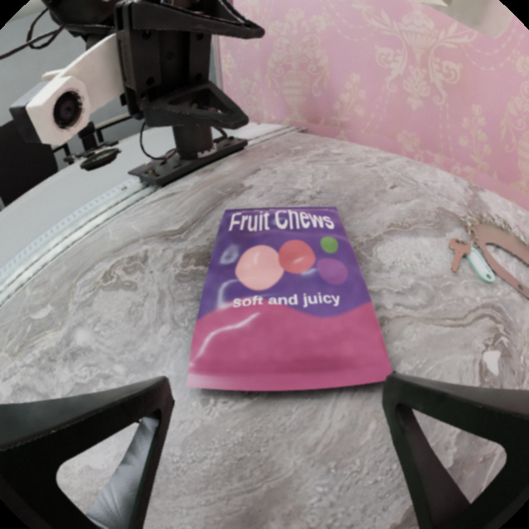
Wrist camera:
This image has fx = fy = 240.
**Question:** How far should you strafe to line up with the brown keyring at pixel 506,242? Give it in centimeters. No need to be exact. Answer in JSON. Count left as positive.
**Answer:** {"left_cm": -28}

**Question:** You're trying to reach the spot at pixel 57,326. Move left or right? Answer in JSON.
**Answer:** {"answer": "left"}

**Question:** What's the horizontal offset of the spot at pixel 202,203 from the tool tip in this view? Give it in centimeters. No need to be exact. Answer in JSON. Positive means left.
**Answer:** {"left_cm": 7}

